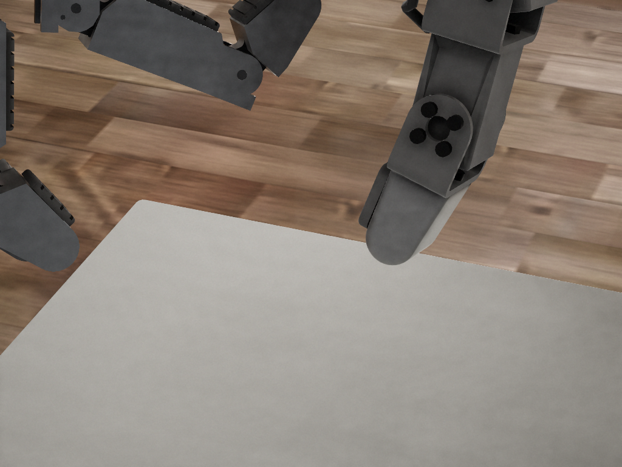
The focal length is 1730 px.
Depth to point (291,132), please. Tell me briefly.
Point (291,132) is at a depth of 2.41 metres.
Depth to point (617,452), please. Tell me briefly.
Point (617,452) is at a depth of 0.64 metres.
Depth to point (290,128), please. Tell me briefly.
Point (290,128) is at a depth of 2.42 metres.
